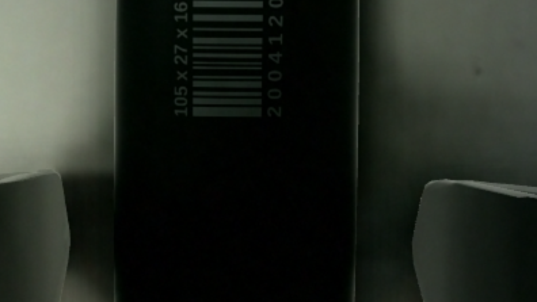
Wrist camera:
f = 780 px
[INFO] side shift to align with the point at (30, 42): Left by 2.5 cm
[INFO] forward gap from the jaw tips along the gripper's pointing direction to the point at (362, 67): 1.1 cm
[INFO] forward fingertip travel left to the point at (30, 42): 1.2 cm
